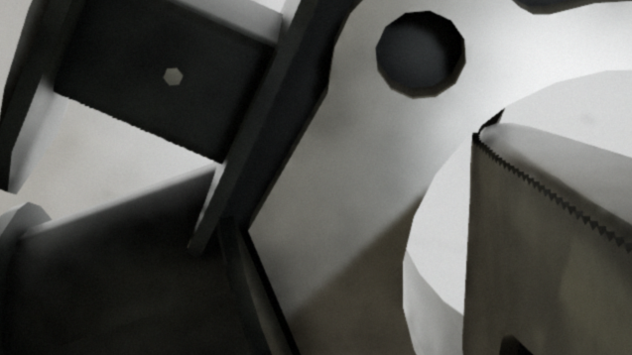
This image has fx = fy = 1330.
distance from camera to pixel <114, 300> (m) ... 0.088
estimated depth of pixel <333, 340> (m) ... 0.090
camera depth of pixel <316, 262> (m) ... 0.088
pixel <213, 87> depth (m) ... 0.087
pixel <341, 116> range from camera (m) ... 0.085
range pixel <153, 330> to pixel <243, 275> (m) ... 0.007
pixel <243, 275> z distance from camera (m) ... 0.087
